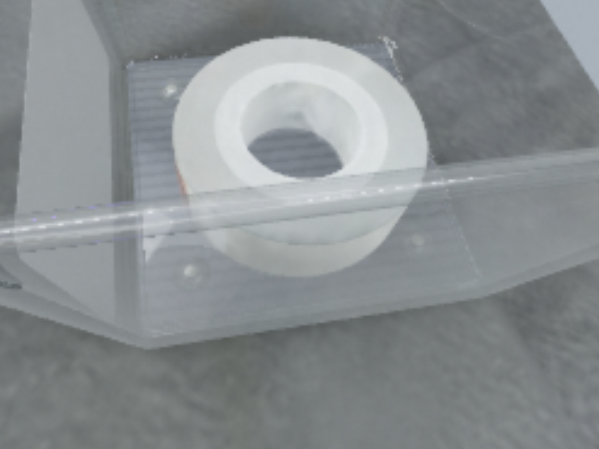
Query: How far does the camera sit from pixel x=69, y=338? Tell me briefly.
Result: 98 mm from the camera.
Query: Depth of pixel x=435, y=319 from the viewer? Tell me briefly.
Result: 112 mm.
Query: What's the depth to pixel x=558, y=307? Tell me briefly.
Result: It's 117 mm away.
